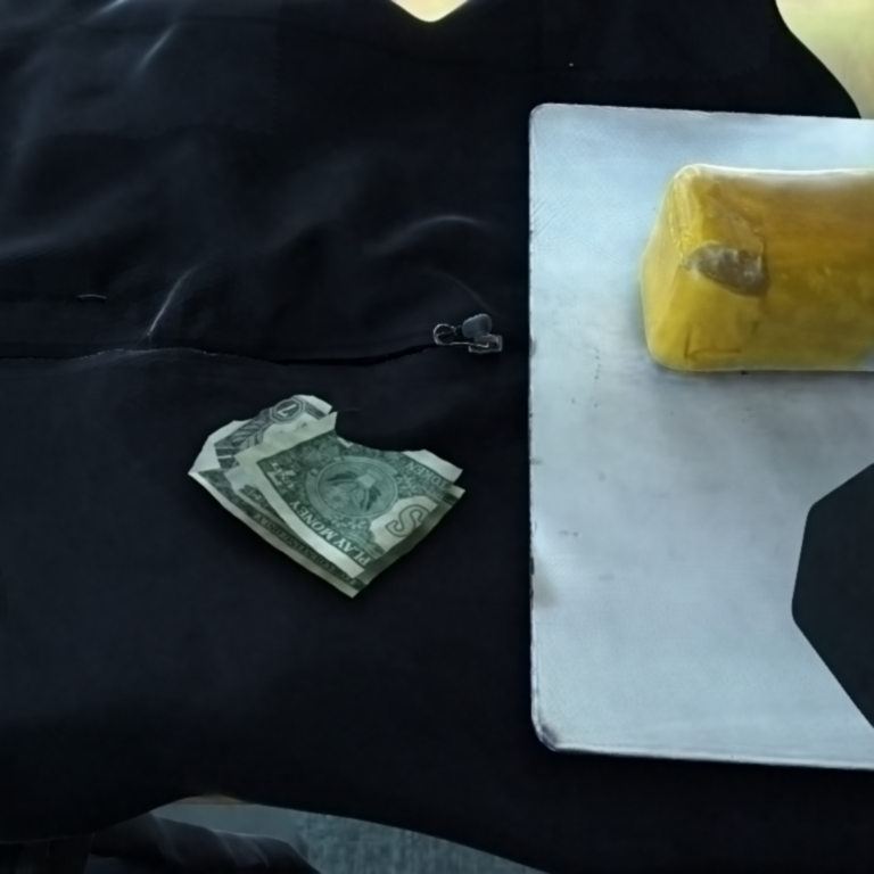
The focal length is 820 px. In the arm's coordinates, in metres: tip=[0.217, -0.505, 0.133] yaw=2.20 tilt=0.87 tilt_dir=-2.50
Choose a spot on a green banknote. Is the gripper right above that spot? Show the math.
Green banknote: at (395, 500)
Where the gripper would land: (433, 791)
Gap right in the picture ≈ -0.014 m
Gap up in the picture ≈ 0.097 m
Picture right, in the arm's axes = (cos(yaw), sin(yaw)) = (cos(2.20), sin(2.20)) = (-0.589, 0.808)
Picture up, in the arm's axes = (-sin(yaw), cos(yaw)) = (-0.808, -0.589)
Move = gap right × picture right + gap up × picture up = -0.014 × (-0.589, 0.808) + 0.097 × (-0.808, -0.589) = (-0.070, -0.068) m
New position = tip + move = (0.217, -0.505) + (-0.070, -0.068) = (0.147, -0.573) m
Length of the move = √((-0.070)² + (-0.068)²) = 0.098 m
Lined up (within 0.02 m)? 0.098 ≥ 0.02, so no
